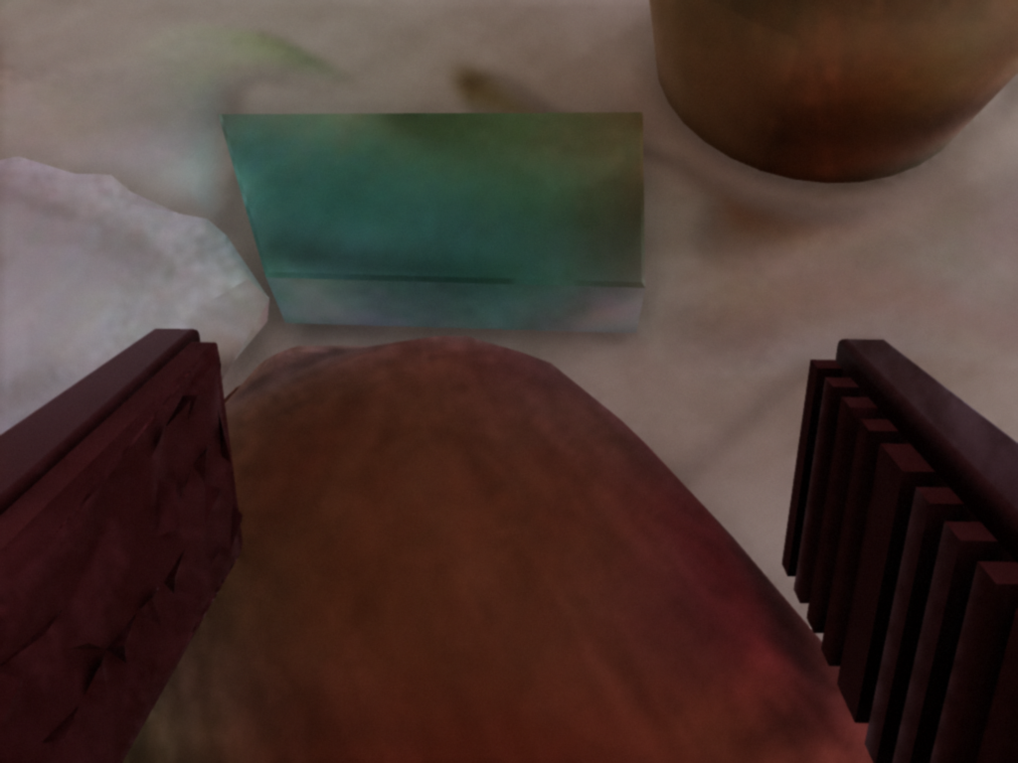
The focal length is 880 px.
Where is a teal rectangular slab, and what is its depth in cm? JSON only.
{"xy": [515, 200], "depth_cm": 18.4}
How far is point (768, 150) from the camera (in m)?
0.20
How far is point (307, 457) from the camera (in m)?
0.12
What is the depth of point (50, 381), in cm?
15.4
